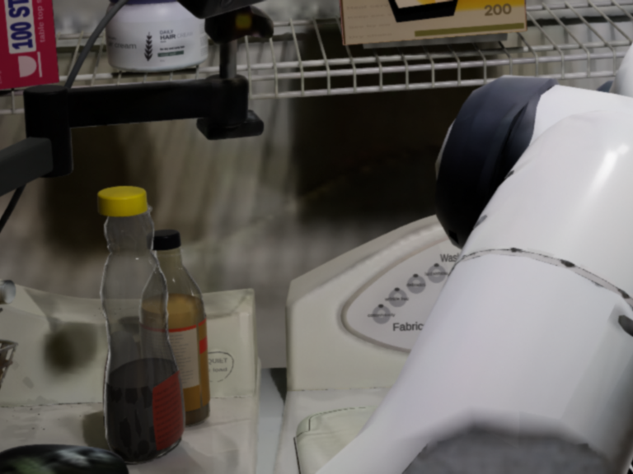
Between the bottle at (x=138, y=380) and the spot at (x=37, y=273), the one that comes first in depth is the bottle at (x=138, y=380).
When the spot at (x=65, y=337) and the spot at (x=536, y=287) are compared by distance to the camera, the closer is the spot at (x=536, y=287).
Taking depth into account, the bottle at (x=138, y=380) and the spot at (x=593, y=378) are 1.04 m apart.
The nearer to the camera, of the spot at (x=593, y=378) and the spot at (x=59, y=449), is the spot at (x=593, y=378).
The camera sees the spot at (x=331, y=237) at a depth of 2.43 m.
